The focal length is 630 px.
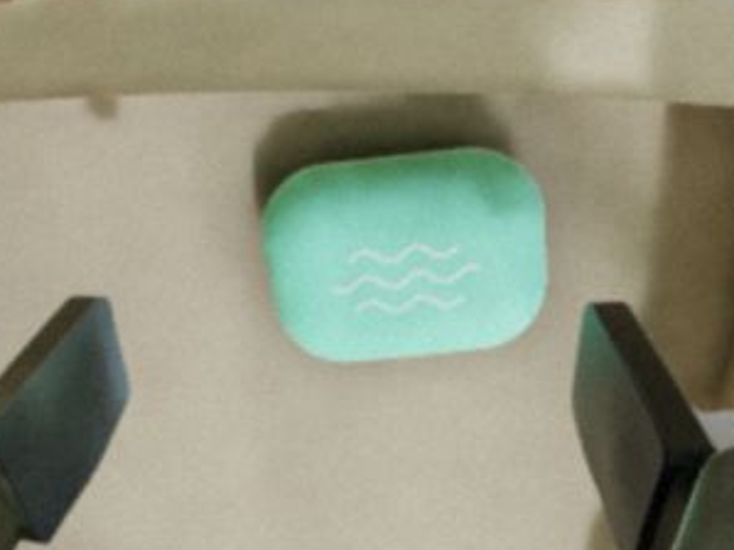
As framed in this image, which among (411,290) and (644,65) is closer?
(644,65)

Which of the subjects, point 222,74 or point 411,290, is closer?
point 222,74

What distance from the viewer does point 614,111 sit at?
132 mm

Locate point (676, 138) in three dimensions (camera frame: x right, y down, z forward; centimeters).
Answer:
(7.3, -3.1, 13.3)

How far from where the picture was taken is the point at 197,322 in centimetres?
15.9

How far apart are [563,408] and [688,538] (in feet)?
0.393

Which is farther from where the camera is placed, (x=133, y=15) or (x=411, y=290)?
(x=411, y=290)

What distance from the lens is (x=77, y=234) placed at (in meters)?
0.152

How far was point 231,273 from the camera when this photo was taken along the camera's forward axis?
15.3 centimetres

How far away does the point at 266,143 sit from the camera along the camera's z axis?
0.458ft

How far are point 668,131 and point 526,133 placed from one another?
0.115 feet

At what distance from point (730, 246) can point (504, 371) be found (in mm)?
67

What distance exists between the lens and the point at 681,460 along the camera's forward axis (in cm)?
6.0

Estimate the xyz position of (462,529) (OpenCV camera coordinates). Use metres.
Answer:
(0.028, 0.079, 0.182)

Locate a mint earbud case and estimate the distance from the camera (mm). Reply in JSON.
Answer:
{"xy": [423, 261], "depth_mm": 124}

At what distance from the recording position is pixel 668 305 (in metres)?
0.150

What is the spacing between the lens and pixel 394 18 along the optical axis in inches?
1.66

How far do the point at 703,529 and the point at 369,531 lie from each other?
0.497ft
